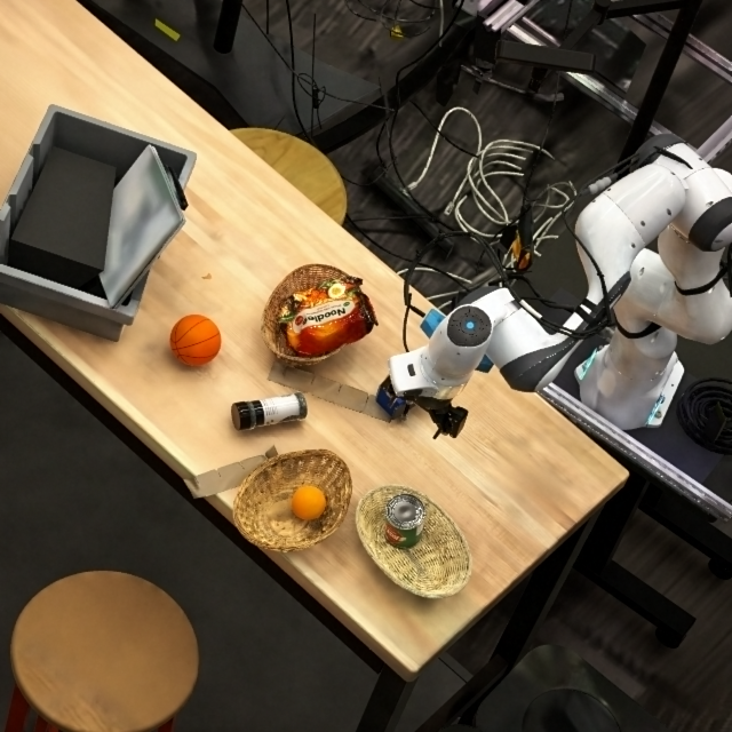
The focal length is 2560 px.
depth of the grey flat slab at column 150, row 182:
4.42 m
the stool at column 82, row 642 depth:
4.48 m
the noodle packet at column 325, row 315 camera range:
4.49 m
the orange toy basketball at column 203, row 335 distance from lens:
4.41 m
viewer distance to the pale yellow basket at column 435, row 590:
4.28 m
the spot at column 321, row 325 z-depth:
4.47 m
